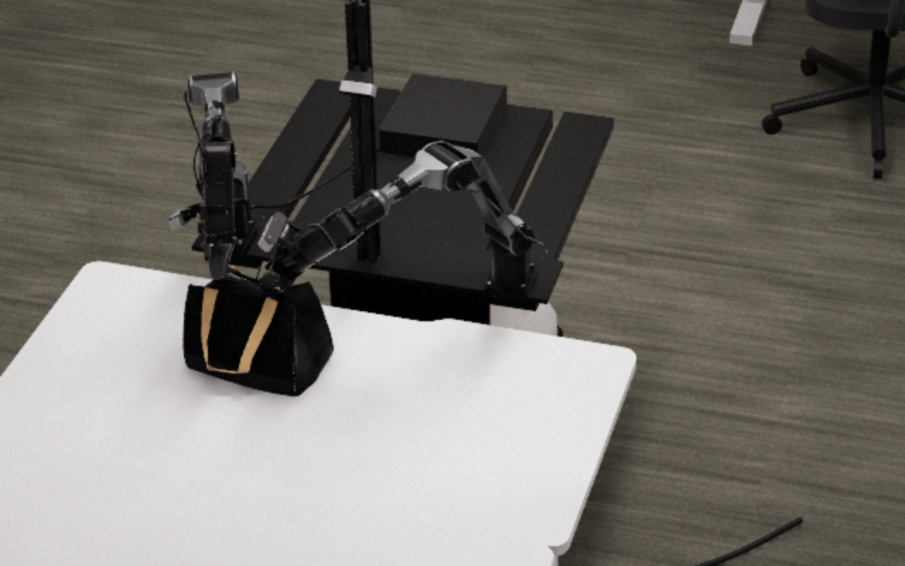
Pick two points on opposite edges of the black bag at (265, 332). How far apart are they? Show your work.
Physical span ≈ 30.0 cm
Endpoints: (183, 316), (333, 346)
Span in pixels = √((333 − 183)² + (346 − 316)²) = 153 px
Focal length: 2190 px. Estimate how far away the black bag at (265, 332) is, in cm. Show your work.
Depth = focal length × physical span / span in pixels = 2190 × 30.0 / 153 = 429.4 cm
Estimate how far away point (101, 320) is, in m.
4.449
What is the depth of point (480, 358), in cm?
432.5
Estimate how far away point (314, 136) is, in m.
5.003
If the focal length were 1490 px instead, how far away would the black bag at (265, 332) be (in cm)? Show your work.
Depth = focal length × physical span / span in pixels = 1490 × 30.0 / 153 = 292.2 cm
